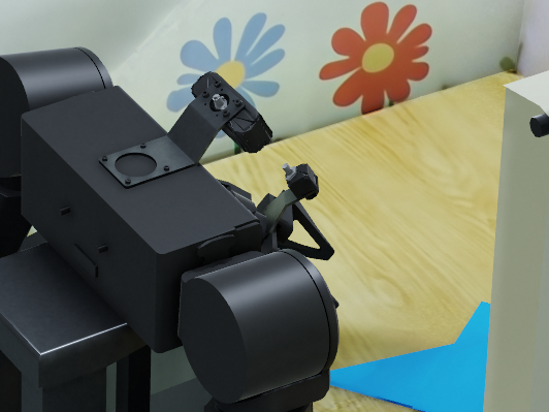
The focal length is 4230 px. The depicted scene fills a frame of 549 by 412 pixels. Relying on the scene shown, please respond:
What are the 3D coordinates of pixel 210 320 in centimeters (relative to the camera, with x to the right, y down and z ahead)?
(-5.9, 10.5, 387.9)

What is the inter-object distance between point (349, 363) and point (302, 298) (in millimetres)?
650

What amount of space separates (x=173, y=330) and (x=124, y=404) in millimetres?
911

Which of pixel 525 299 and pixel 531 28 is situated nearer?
pixel 525 299

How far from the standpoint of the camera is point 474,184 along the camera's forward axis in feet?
15.69

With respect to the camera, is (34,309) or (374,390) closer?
(34,309)

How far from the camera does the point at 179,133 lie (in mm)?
4030

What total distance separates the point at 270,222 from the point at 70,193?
43.4 cm

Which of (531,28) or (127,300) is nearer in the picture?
(127,300)

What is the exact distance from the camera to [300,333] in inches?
152.13

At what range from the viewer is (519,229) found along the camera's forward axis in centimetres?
362.6

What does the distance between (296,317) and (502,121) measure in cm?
107.0

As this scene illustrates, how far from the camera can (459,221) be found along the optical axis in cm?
472.5

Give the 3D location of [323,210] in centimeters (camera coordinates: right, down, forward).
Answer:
(5.5, 0.5, 473.3)

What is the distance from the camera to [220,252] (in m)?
3.93

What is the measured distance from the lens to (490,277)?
4643mm

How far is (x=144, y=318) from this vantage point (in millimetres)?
3959

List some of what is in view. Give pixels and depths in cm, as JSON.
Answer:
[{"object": "blue paper sheet", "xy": [455, 376], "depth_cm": 449.3}]
